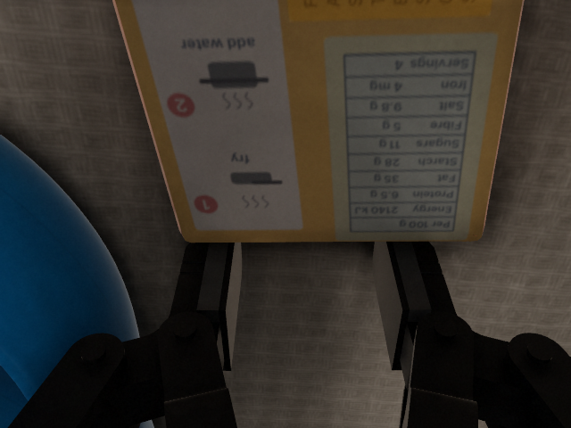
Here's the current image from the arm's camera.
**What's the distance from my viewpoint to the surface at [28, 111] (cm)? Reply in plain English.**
I'd estimate 14.6 centimeters.

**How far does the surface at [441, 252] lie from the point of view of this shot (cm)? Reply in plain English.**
Roughly 17.5 centimeters from the viewpoint.

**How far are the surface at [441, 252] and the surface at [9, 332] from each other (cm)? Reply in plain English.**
It's about 11.9 centimeters.

